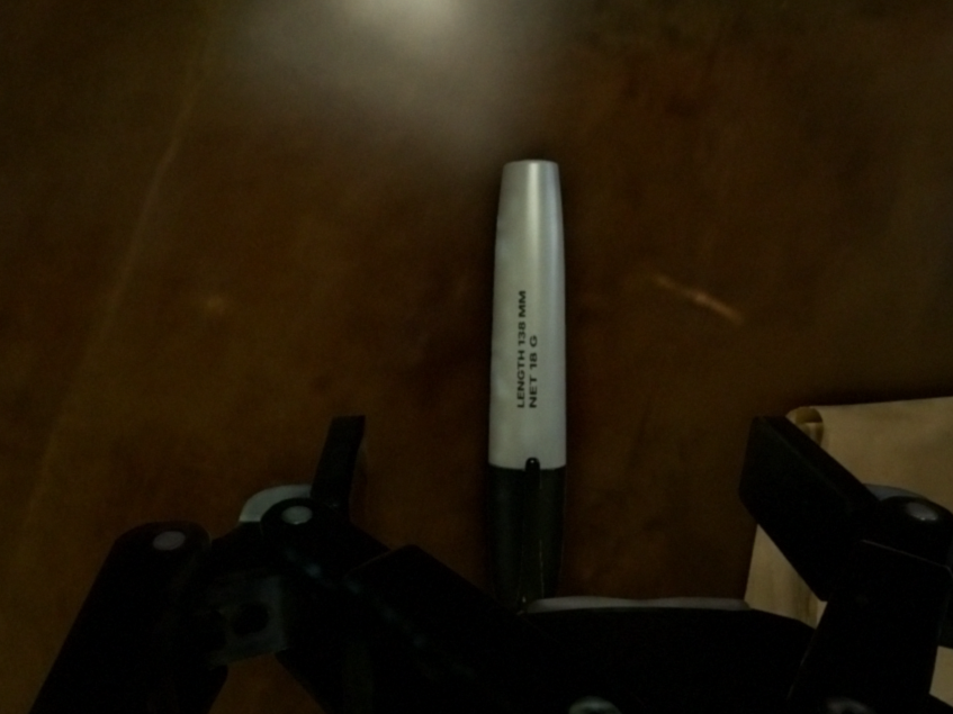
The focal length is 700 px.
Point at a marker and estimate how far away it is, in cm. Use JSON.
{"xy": [528, 294], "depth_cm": 19.0}
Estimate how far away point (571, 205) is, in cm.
20.2
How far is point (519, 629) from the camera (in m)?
0.080
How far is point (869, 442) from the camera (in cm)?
19.3
